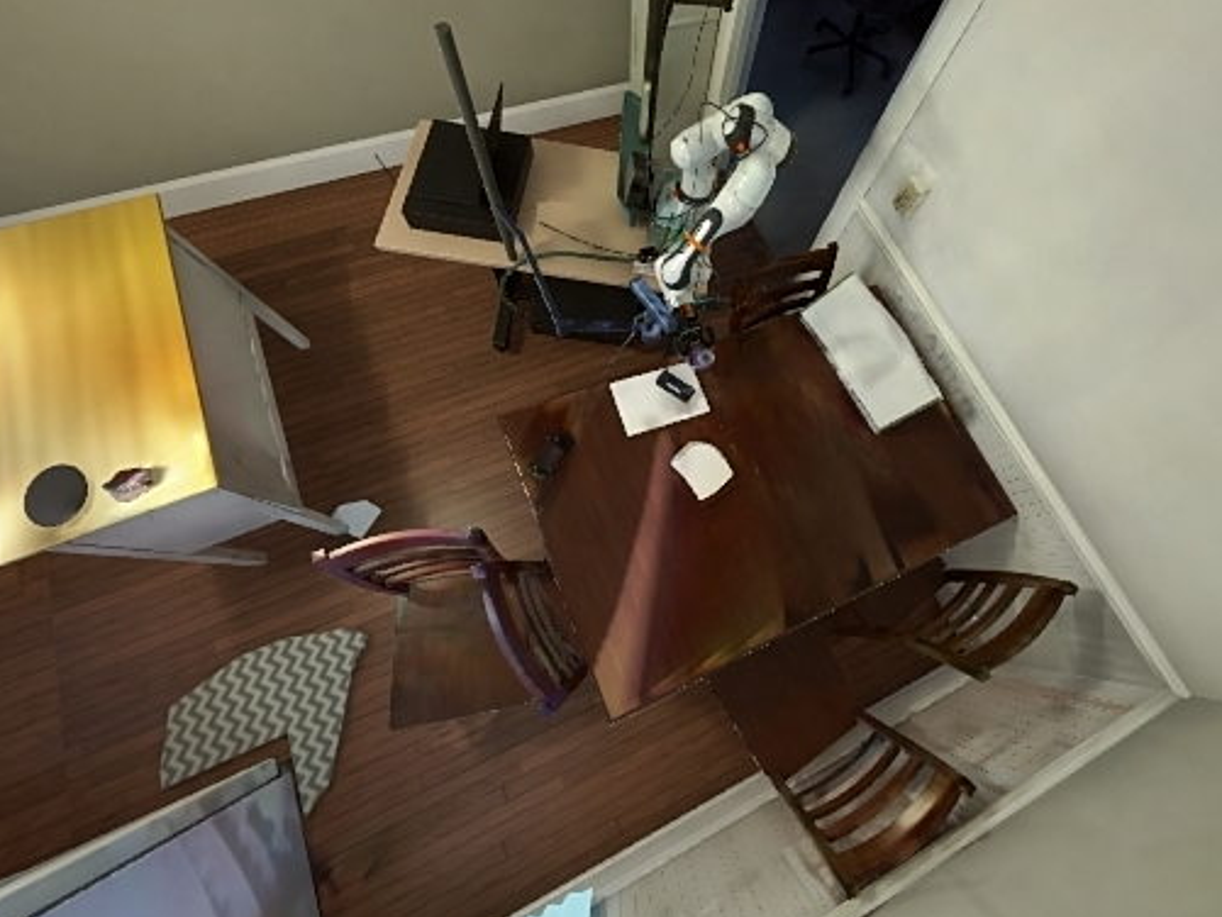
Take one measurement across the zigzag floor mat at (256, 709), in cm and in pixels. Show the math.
True span ≈ 59.6 cm
Endpoints: (185, 696), (341, 725)
Apparent span = √((341 − 185)² + (725 − 696)²) = 159 px
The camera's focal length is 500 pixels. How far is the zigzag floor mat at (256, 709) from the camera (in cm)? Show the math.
Distance = focal length × true span ÷ apparent span = 500 × 59.6 ÷ 159 = 187.4 cm
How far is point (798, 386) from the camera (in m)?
1.814
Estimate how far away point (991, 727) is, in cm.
170.4
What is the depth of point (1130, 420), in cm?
131.5
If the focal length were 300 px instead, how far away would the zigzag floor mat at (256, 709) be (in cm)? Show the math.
Distance = focal length × true span ÷ apparent span = 300 × 59.6 ÷ 159 = 112.5 cm
